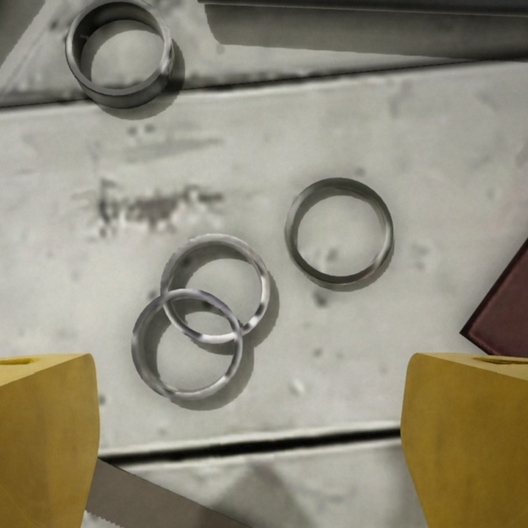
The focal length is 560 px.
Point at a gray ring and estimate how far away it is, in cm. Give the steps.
Pixel: (78, 41)
Endpoints: (65, 54), (174, 54)
Apparent span = 174 − 65 = 109 px
Physical span ≈ 3.0 cm
Distance from the camera = focal length × physical span ÷ apparent span = 560 × 3.0 ÷ 109 = 15.4 cm
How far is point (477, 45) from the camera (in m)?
0.16
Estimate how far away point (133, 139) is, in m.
0.16
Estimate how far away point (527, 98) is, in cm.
15.8
